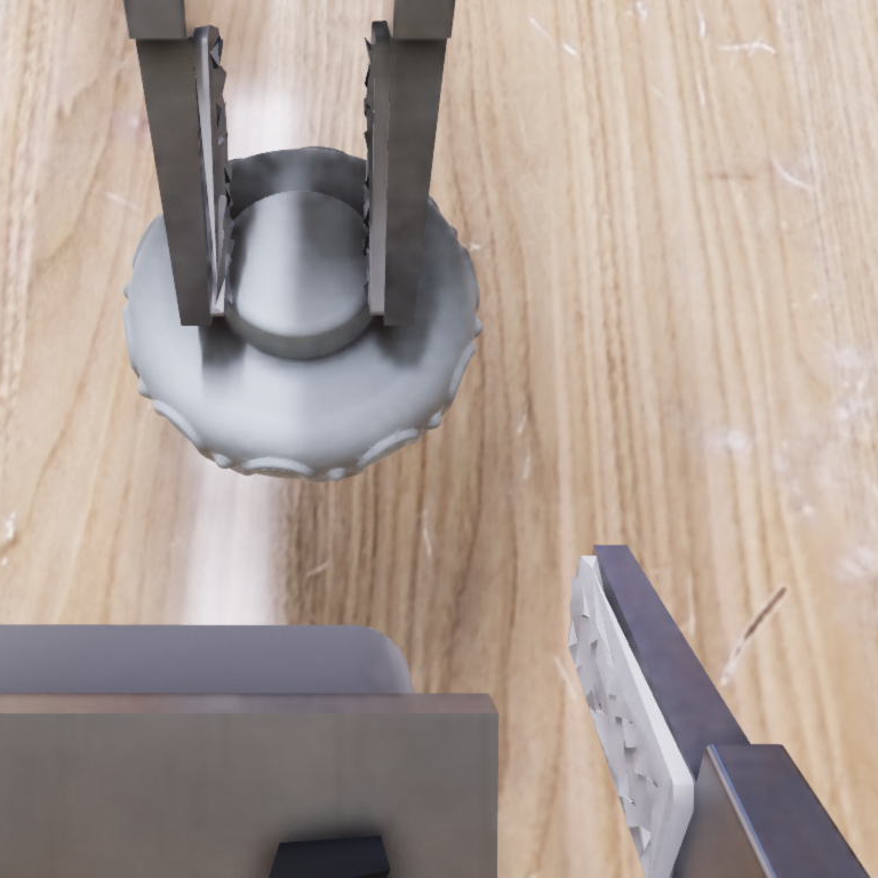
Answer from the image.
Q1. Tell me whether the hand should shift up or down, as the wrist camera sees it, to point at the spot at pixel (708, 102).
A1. Up

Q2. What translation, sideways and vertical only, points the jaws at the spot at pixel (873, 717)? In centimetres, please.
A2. Right 17.4 centimetres, down 13.3 centimetres

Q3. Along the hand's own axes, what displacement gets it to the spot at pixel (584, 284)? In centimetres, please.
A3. Right 9.7 centimetres, down 2.9 centimetres, forward 22.0 centimetres

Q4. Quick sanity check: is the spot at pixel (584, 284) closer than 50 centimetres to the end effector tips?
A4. Yes

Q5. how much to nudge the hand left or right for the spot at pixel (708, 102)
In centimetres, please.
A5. Right 15.0 centimetres

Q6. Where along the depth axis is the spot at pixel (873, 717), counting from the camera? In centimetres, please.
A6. 29.1 centimetres

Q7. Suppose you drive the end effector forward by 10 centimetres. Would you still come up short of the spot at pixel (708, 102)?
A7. Yes

